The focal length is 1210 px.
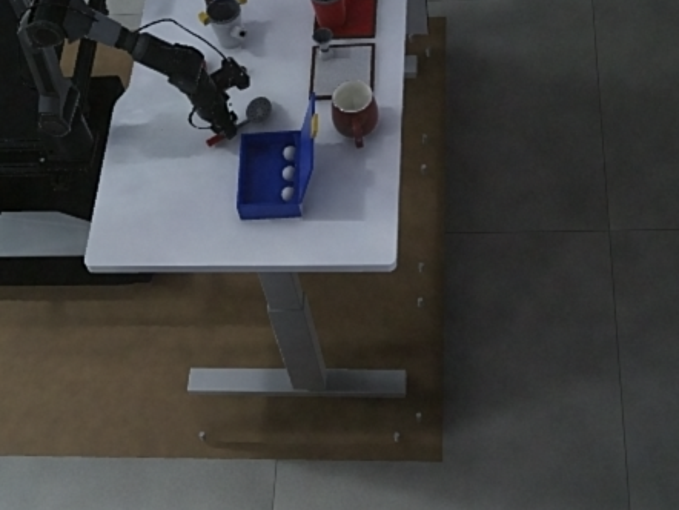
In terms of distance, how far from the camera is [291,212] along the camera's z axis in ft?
7.50

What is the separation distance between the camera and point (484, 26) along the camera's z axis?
3474 millimetres

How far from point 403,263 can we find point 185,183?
0.88m

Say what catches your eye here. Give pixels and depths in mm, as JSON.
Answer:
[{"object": "red tin", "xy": [327, 3], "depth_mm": 2448}, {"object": "ice chest", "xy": [257, 151], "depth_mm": 2372}, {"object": "dark red mug", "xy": [360, 123], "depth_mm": 2311}]

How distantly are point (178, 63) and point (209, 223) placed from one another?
31.7cm

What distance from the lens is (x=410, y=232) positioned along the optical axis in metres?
3.14

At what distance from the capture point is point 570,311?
2.98m

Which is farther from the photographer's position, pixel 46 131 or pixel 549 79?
pixel 549 79

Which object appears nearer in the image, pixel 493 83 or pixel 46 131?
pixel 46 131

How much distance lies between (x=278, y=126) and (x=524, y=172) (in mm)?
990

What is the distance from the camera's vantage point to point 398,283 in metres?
3.07

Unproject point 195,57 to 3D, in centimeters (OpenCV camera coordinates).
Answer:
(-26.0, -35.7, 219.1)

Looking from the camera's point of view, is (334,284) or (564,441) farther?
(334,284)

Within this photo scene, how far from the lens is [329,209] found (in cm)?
230.1

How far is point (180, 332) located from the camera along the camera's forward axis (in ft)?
10.04

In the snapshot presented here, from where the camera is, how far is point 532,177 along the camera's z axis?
10.465 ft

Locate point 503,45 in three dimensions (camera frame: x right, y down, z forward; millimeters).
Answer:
(459, -589, 3431)

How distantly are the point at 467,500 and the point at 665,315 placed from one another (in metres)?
0.67
